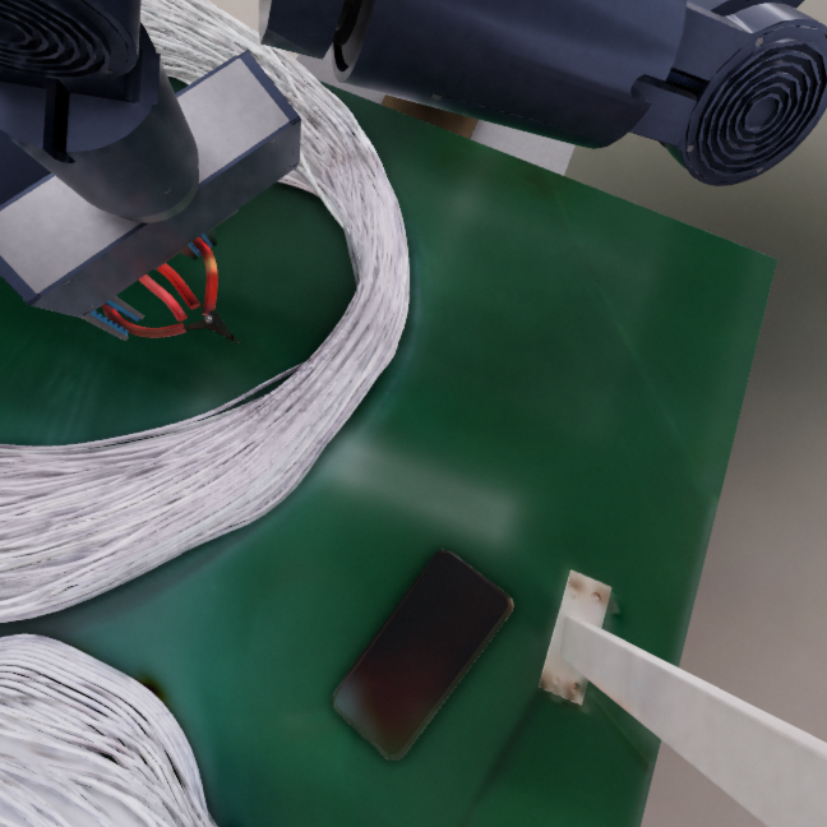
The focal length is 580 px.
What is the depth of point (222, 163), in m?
0.296
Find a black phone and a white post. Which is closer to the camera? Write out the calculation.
Black phone: pixel (425, 615), depth: about 50.7 cm
White post: pixel (751, 740), depth: about 23.9 cm
Depths: 23.9 < 50.7
Closer: white post
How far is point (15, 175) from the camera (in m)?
0.360
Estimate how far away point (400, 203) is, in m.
0.619
